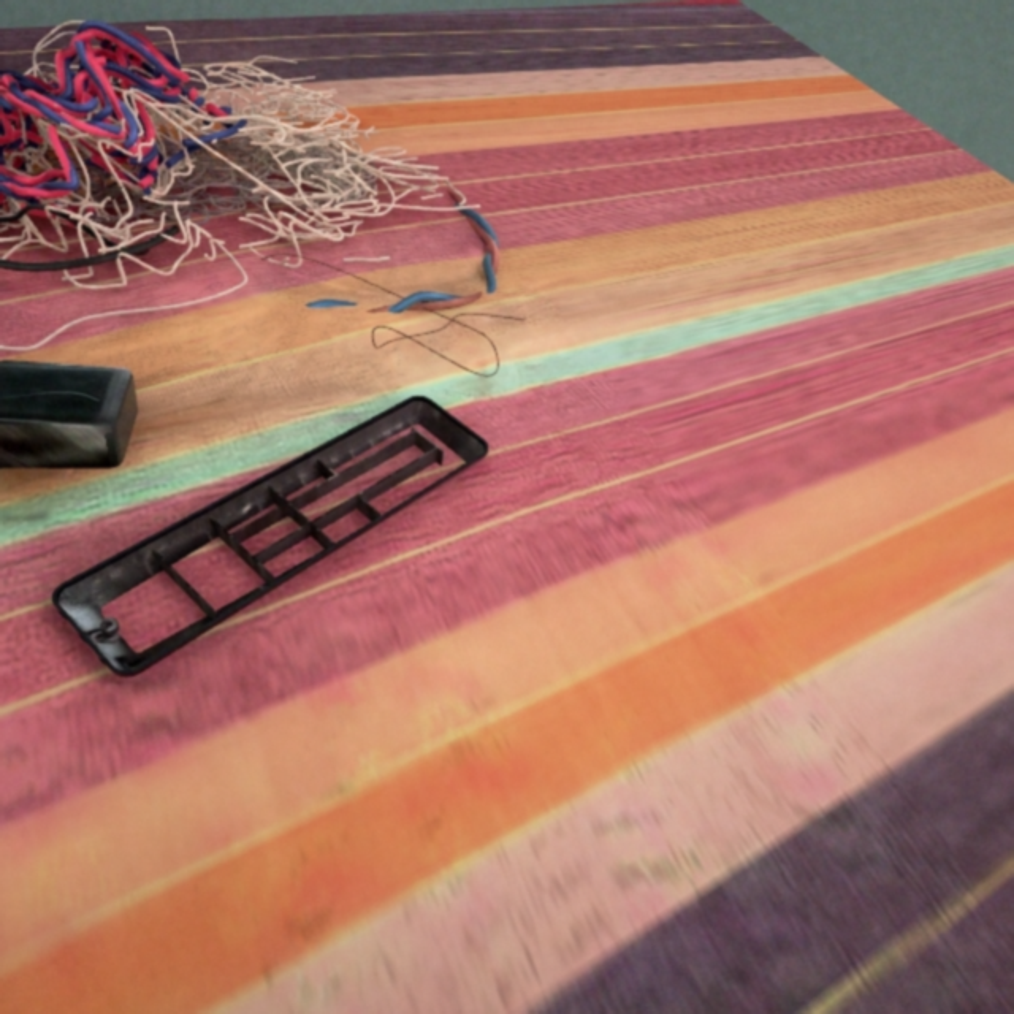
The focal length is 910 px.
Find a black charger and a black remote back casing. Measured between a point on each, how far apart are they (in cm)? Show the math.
Black charger: pixel (76, 431), depth ~ 35.4 cm
Black remote back casing: pixel (173, 541), depth ~ 34.4 cm
Gap across the image ~ 5.9 cm
Depth gap = 35.4 - 34.4 = 1.0 cm
Total distance = sqrt(gap across the image**2 + depth gap**2) = sqrt(5.9**2 + 1.0**2) = 6.0 cm
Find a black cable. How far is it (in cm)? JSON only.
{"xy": [60, 265], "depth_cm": 42.6}
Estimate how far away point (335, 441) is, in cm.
38.8
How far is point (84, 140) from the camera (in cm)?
46.0
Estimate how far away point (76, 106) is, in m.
0.439
